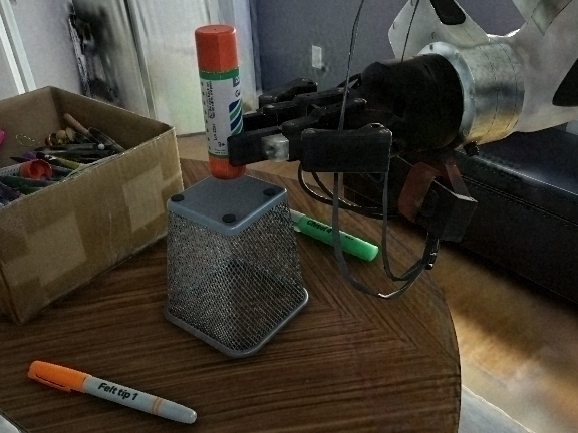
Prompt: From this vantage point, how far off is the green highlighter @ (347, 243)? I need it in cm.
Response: 50.9 cm

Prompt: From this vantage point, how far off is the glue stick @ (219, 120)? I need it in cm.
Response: 34.7 cm

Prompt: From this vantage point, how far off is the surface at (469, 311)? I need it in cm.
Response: 179.2 cm

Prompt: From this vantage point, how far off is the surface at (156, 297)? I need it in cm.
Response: 46.8 cm

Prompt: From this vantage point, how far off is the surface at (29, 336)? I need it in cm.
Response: 42.9 cm

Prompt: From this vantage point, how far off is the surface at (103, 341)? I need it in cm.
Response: 42.4 cm

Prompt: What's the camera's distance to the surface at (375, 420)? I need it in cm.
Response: 36.1 cm

